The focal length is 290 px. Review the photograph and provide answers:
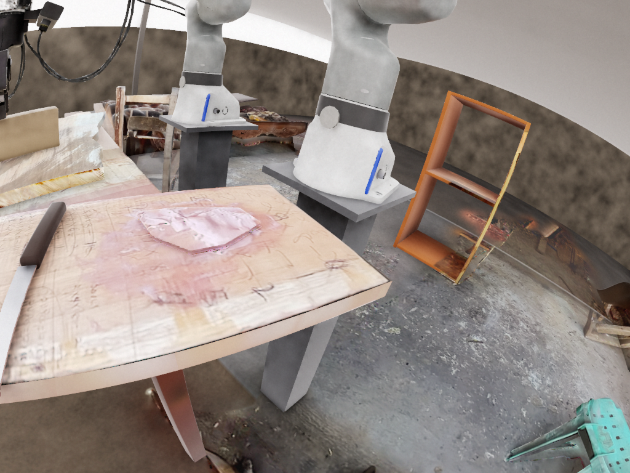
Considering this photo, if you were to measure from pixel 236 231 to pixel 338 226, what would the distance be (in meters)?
0.272

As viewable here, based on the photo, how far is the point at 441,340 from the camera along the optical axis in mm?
1267

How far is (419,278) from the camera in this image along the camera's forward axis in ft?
5.650

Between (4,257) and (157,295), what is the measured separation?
0.151 metres

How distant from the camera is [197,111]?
65.8 cm

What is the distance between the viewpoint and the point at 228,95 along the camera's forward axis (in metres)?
0.712

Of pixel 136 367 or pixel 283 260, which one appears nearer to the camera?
pixel 136 367

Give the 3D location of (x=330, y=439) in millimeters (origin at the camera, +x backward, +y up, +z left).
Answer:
(-769, -653, -51)

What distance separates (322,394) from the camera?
91.8 centimetres

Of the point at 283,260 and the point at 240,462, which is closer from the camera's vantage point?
the point at 283,260

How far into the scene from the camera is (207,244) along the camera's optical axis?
21.5cm

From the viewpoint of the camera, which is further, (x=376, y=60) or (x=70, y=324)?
(x=376, y=60)

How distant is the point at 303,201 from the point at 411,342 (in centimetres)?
101.4

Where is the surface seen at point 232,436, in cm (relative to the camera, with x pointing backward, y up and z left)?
(-75.4, -65.1, 26.9)

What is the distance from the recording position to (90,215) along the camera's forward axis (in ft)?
0.698

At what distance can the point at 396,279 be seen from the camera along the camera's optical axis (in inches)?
65.20

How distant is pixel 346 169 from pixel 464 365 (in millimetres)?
1213
